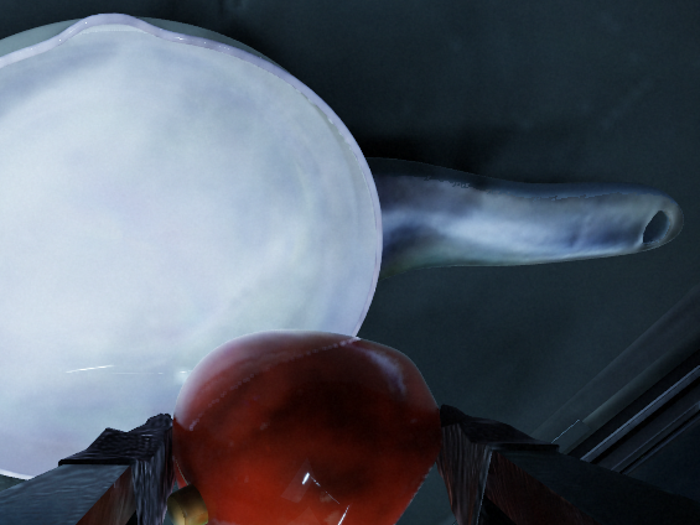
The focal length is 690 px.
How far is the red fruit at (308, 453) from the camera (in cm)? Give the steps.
Real span ≈ 4.8 cm
Opposite edges: (188, 375), (402, 514)
Span in the image = √((402 - 188)² + (514 - 375)²) = 255 px
Distance = focal length · real span / span in the image = 690 · 4.8 / 255 = 13.0 cm
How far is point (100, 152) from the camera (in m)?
0.157
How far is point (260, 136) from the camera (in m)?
0.167
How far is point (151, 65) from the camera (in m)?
0.147
